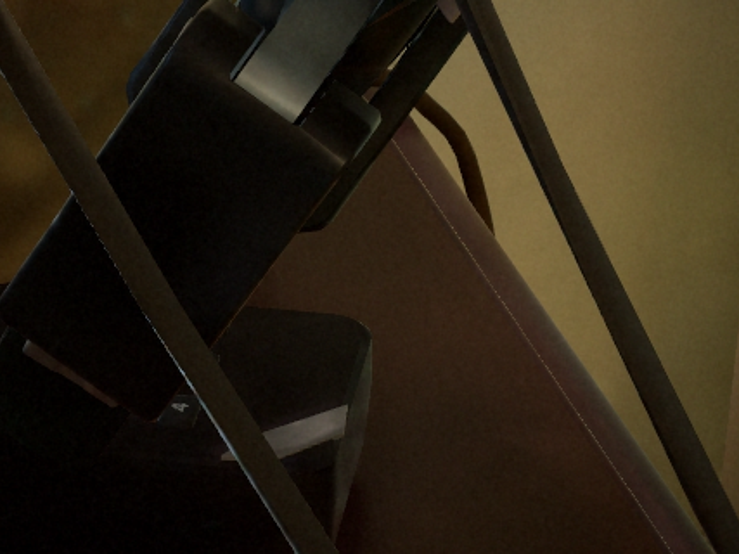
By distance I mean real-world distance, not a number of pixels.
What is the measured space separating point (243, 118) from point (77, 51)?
169 millimetres

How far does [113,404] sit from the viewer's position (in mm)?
459

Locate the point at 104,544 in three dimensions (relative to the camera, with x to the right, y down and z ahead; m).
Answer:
(-0.043, 0.043, 0.519)

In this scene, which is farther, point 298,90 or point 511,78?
point 298,90

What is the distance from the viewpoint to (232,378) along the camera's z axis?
534 mm

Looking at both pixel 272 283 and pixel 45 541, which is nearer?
pixel 45 541

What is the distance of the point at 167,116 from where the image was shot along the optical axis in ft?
1.327

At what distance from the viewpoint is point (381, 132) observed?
1.467 ft

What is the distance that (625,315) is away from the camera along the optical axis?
21.7 centimetres

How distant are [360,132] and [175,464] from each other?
0.401ft

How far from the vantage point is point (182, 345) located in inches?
8.17

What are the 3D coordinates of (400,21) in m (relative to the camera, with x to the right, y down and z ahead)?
(0.004, -0.034, 0.423)

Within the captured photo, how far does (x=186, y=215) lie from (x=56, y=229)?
0.019 meters

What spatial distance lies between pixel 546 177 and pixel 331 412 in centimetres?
31.8

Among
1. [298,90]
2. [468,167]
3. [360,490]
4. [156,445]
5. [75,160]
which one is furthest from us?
[468,167]

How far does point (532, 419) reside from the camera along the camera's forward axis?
57.5 cm

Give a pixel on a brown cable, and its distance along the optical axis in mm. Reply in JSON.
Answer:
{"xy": [457, 146], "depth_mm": 707}

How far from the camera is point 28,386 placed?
47.7 cm
